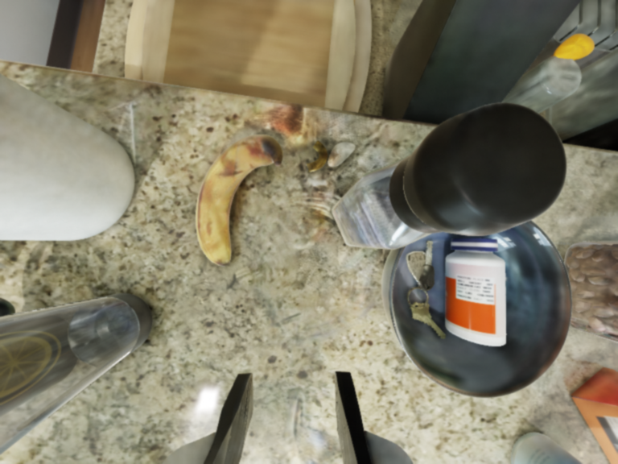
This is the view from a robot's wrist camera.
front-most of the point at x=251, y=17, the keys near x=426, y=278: the keys near x=426, y=278
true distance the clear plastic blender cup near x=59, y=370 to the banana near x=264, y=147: 9.2in
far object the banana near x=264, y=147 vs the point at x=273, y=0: the point at x=273, y=0
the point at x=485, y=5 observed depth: 7.7in
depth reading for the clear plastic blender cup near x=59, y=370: 5.0in
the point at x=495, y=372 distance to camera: 7.4in
